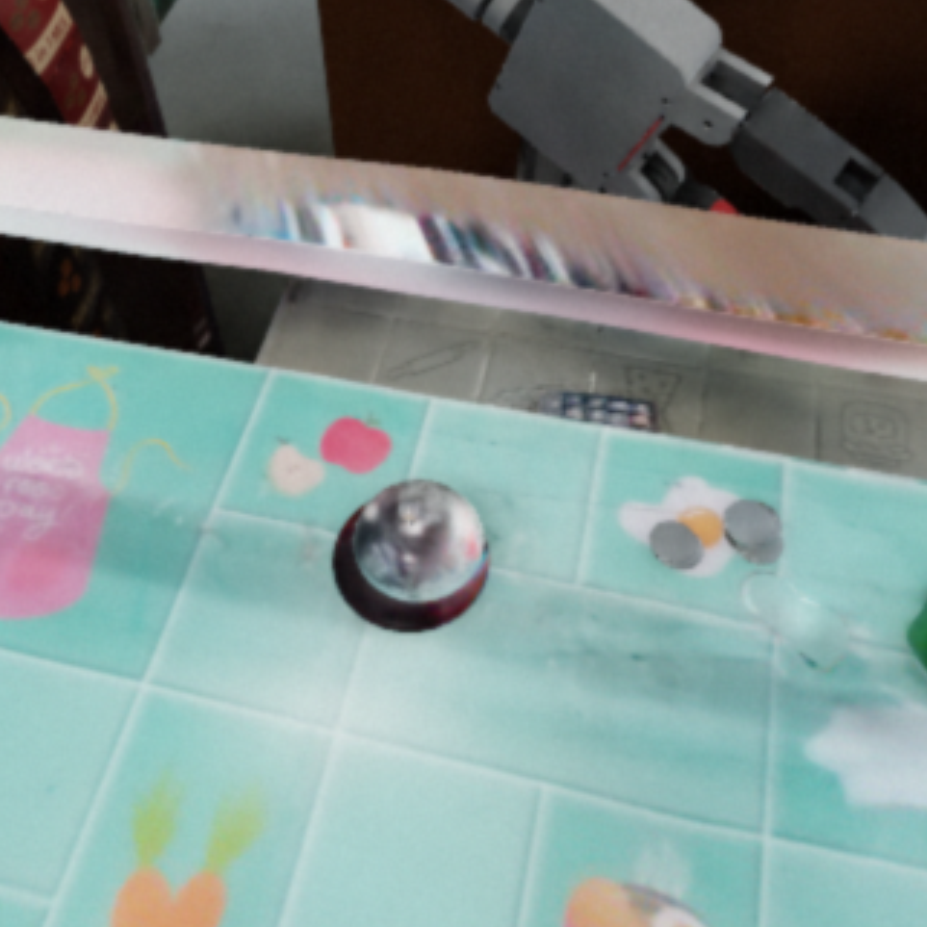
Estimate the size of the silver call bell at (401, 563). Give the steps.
True size ≈ 8.0 cm
Endpoints: (341, 594), (481, 523)
Apparent size = sqrt((481 - 341)^2 + (594 - 523)^2) = 157 px
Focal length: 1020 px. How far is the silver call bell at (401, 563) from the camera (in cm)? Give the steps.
Distance from the camera = focal length * true size / apparent size = 1020 * 8.0 / 157 = 52.0 cm
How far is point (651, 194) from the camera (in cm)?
76.4
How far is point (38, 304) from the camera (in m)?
1.039
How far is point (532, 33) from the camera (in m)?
0.701
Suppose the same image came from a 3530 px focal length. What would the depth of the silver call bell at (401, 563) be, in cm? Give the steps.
Distance from the camera = focal length * true size / apparent size = 3530 * 8.0 / 157 = 179.9 cm
